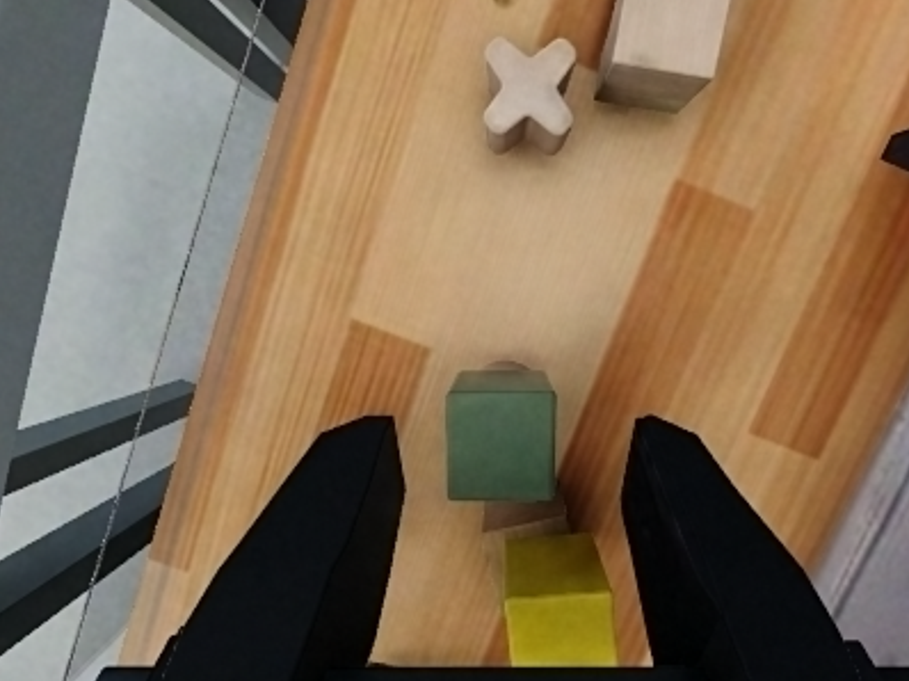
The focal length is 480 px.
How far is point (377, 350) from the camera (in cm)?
16.9
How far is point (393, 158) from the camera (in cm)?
15.9
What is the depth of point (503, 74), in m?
0.132
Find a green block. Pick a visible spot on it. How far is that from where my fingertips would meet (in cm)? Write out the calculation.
Where the fingertips would meet: pixel (504, 467), depth ≈ 9.2 cm
Green block: pixel (489, 410), depth ≈ 11.3 cm
Ahead = object depth − fingertip depth = 11.3 − 9.2 = 2.1 cm
Right of the fingertips ≈ -0.3 cm
Down from the fingertips ≈ -0.8 cm
Total distance = √(ahead² + right² + down²) = √(2.1² + (-0.3)² + (-0.8)²) = 2.3 cm
